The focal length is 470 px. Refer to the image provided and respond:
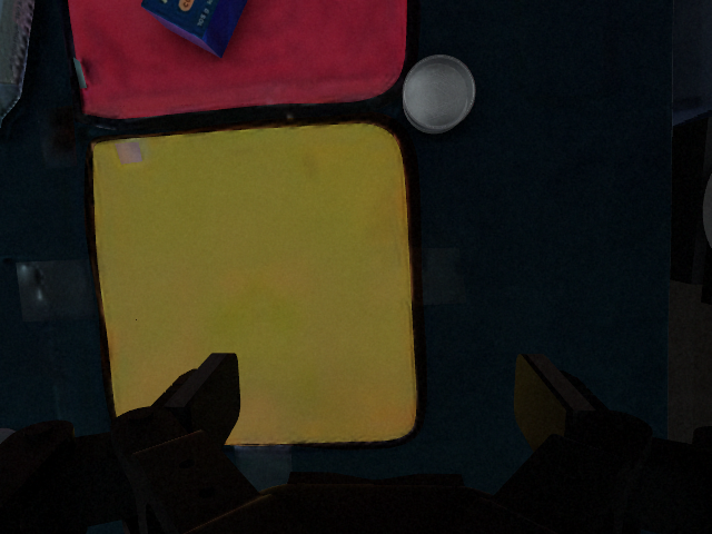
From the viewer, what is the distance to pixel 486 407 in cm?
42.5

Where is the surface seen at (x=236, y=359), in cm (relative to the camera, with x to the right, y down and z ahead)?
(-3.7, 2.9, 14.4)

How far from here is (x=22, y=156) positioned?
0.425 m

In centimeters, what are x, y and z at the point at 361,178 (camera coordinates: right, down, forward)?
(0.4, -7.7, 40.7)

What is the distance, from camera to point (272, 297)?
1.387ft

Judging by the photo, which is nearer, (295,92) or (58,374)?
(295,92)

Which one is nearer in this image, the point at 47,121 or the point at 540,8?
the point at 540,8

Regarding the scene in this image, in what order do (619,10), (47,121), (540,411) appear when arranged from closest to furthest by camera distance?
(540,411)
(619,10)
(47,121)

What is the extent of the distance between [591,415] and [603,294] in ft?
1.144

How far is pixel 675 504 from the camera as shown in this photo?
0.091 m

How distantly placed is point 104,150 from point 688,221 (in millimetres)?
518

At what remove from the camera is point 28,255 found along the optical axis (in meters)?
0.435

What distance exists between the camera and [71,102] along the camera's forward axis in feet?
1.370

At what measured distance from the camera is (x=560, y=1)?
385 millimetres

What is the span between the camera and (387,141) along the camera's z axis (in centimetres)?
40.2

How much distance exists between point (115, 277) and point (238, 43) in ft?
0.770

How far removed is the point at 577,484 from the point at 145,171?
0.427m

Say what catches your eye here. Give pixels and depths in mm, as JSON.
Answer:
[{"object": "yellow cloth", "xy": [205, 236], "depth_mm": 420}]
